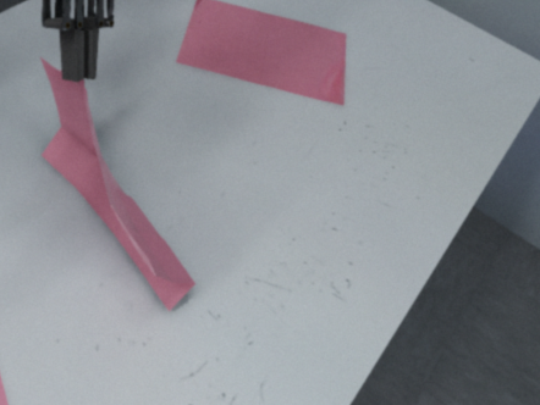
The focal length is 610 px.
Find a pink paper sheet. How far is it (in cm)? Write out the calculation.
Location: (270, 44)
Opposite edges: (187, 29), (345, 70)
Span in the image = sqrt((345 - 187)^2 + (70 - 29)^2) = 163 px
Actual span ≈ 29.8 cm
Depth = focal length * actual span / span in the image = 610 * 29.8 / 163 = 111.5 cm
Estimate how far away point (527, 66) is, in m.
1.219
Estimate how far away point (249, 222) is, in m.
0.858
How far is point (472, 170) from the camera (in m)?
1.000
